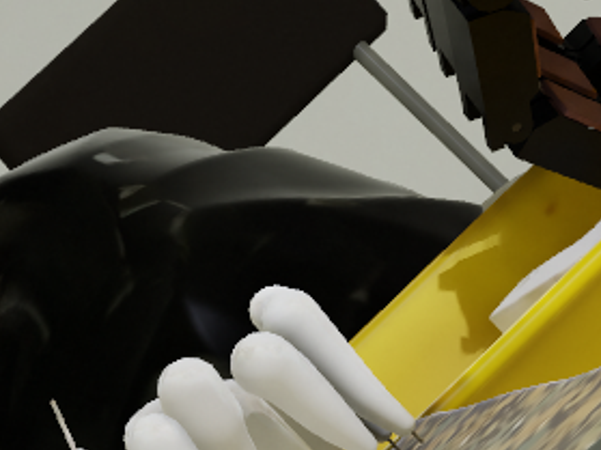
- For this photo, is point [343, 362] or point [543, 33] closer to the camera? Tell me briefly.
- Point [343, 362], by the look of it.
- Please report the distance between the lens and point [492, 321]. (in meters) Tell me briefly.
- Close to 1.59 m.
- Say the depth of point [287, 403]. (in meters) Answer in a sentence.
- The camera is 1.23 m from point [287, 403].
- What's the length of the vector from point [235, 207] to point [287, 403] (meters)? Tell me briefly.
- Close to 0.58 m.
- Tell me how far it is between point [492, 321] and point [322, 261]. (in meters) Tell me briefly.
- Around 0.22 m, point to point.
- Which is more close to camera, point [498, 352] or point [322, 261]? Tell me briefly.
- Point [498, 352], it seems.
- What's the camera depth reading for point [235, 207] (meters)? Tell me briefly.
- Estimated at 1.80 m.
